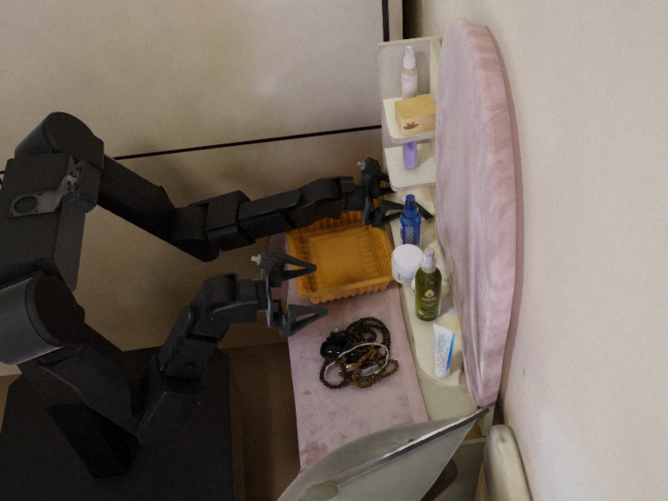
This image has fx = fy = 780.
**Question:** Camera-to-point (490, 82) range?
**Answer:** 101 centimeters

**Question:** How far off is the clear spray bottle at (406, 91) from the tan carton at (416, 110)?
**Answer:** 6 centimeters

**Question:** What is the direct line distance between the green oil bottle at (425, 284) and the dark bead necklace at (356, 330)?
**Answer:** 25 centimeters

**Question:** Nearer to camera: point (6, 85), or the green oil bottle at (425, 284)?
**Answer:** the green oil bottle at (425, 284)

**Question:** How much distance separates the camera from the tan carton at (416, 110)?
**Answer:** 142 centimeters

